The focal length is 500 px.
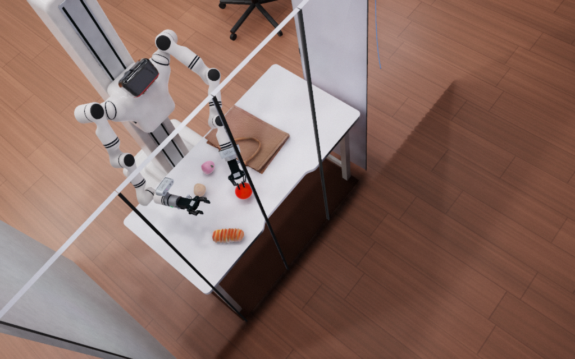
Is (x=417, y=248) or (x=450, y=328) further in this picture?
(x=417, y=248)

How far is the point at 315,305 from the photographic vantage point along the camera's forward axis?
2935 millimetres

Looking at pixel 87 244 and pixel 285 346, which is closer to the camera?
pixel 285 346

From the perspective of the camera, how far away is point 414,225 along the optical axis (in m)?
3.073

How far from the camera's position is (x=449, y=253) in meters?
2.967

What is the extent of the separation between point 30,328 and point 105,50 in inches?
48.63

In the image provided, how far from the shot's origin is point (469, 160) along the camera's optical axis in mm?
3220

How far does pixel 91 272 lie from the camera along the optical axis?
3.217 m

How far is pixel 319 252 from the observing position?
10.096ft

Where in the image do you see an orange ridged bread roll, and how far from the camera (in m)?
(233, 236), 2.349 m

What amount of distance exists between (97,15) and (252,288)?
68.58 inches

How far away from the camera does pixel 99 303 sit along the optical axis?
8.548 ft

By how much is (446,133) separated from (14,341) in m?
3.032

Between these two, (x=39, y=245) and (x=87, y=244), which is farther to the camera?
(x=87, y=244)

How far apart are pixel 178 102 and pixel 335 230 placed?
1.548 meters

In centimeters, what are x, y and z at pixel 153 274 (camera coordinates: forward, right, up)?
(315.6, -84.2, -59.5)

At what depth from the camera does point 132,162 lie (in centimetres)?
225.1

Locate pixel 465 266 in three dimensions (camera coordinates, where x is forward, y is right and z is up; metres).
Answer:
(2.923, 1.038, -0.505)
